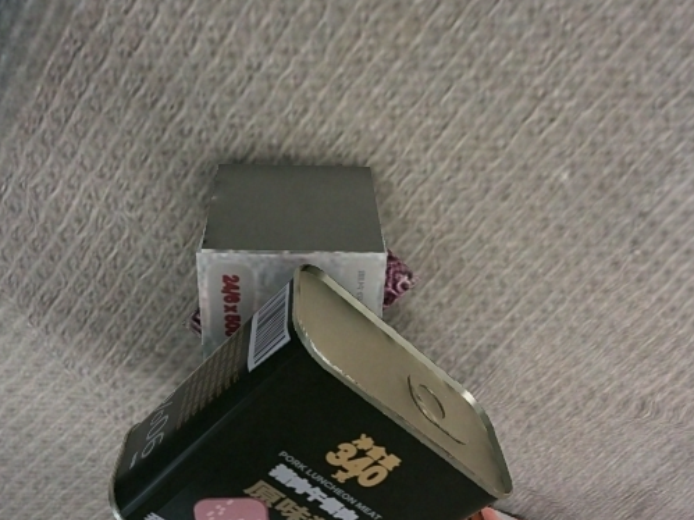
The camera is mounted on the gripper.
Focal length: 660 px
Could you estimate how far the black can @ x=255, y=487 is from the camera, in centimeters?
Approx. 19.8 cm
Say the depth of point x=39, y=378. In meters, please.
Approx. 0.302 m
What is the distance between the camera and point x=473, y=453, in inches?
Approx. 8.4 in
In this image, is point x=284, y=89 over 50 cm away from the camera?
No
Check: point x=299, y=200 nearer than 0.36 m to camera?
Yes
